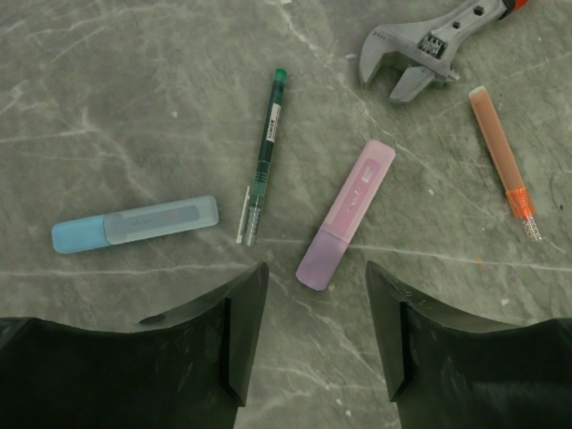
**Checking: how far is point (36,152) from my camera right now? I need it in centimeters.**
24.4 centimeters

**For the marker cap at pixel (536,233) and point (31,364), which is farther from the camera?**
The marker cap at pixel (536,233)

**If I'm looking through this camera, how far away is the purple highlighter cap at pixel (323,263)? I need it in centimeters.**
17.2 centimeters

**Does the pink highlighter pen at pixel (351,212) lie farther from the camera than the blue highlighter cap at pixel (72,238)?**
No

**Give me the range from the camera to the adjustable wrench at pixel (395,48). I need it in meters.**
0.173 meters

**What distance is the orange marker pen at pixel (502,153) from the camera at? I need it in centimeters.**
15.9 centimeters

